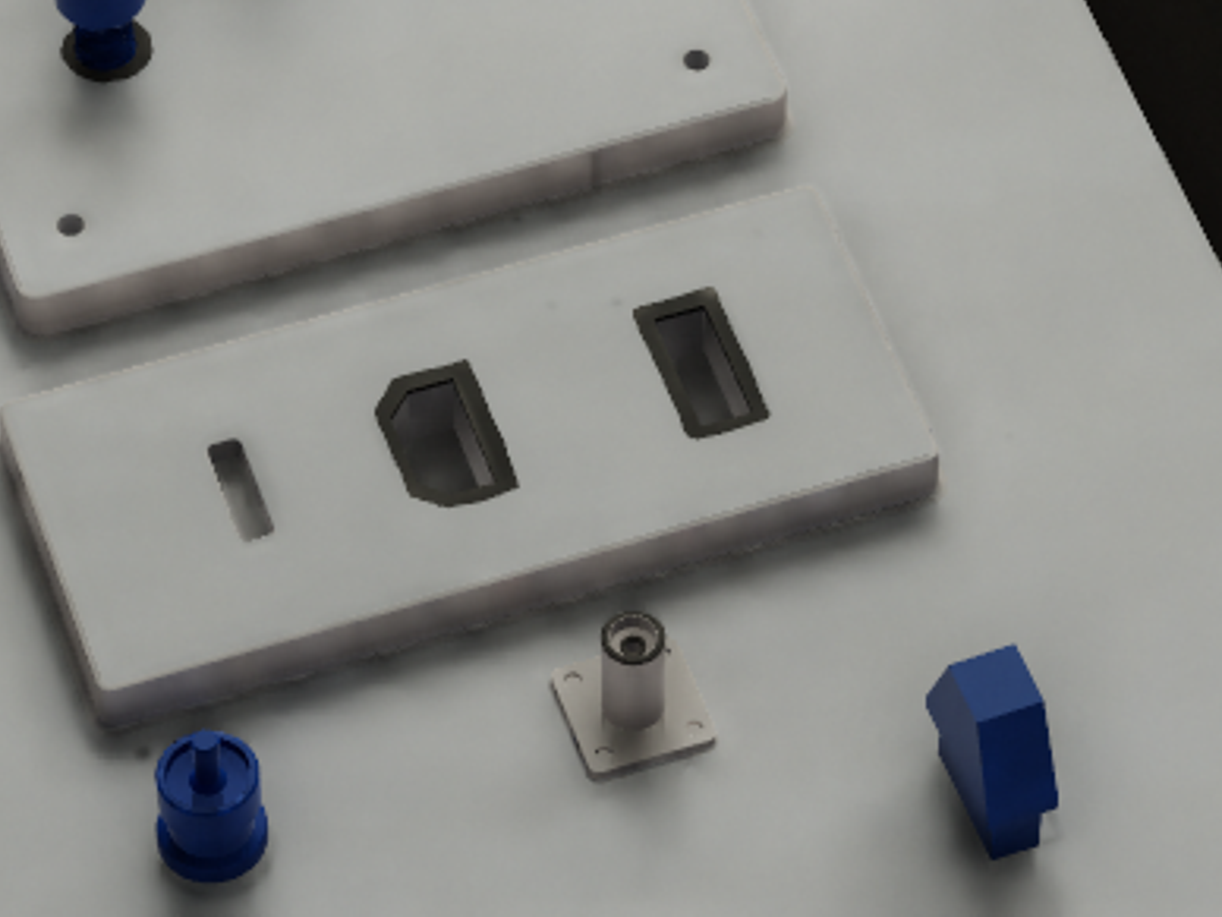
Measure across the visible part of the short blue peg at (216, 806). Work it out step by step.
Actual size ≈ 1.3 cm
Endpoints: (157, 806), (261, 806)
Size in pixels = 261 − 157 = 104 px
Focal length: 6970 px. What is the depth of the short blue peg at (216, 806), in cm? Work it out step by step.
Distance from the camera = focal length × actual size / size in pixels = 6970 × 1.3 / 104 = 87.1 cm
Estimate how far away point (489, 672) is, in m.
0.912
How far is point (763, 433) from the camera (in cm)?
92.8
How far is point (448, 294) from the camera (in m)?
0.943
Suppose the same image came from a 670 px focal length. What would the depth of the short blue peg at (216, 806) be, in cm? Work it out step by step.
Distance from the camera = focal length × actual size / size in pixels = 670 × 1.3 / 104 = 8.4 cm
